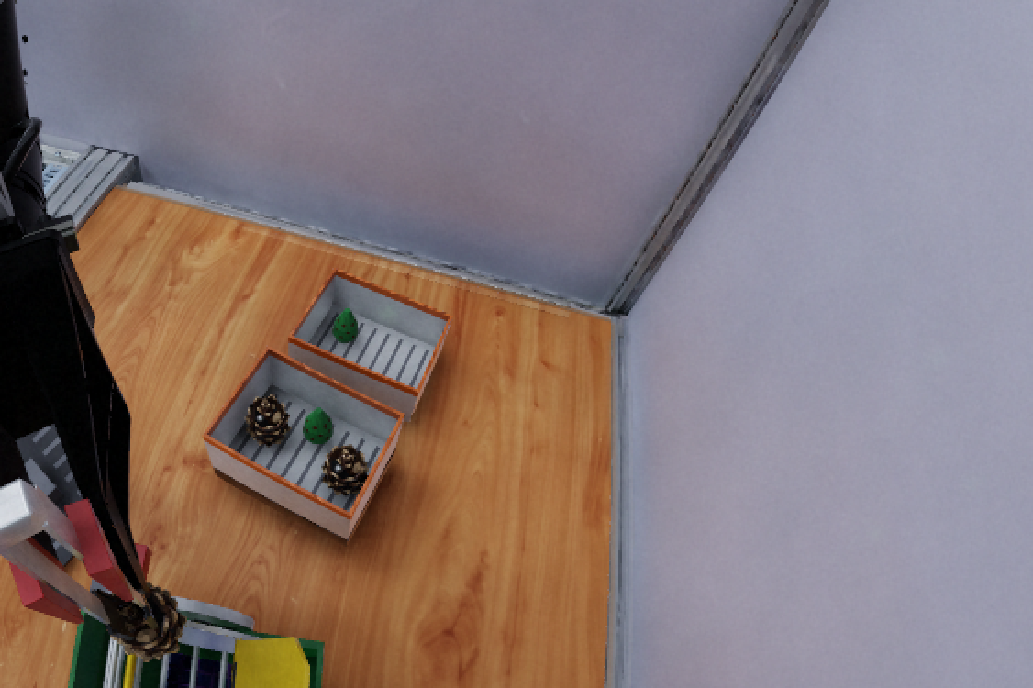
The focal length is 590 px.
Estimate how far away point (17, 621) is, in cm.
33.8
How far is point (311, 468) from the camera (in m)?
0.50
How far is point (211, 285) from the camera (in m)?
0.63
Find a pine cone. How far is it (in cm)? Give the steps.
Position in the image: (345, 457)
Edge pixels: (344, 445), (344, 495)
Size in the image = 495 - 445 = 50 px
Real size ≈ 4.3 cm
Depth = focal length * real size / size in the image = 590 * 4.3 / 50 = 50.7 cm
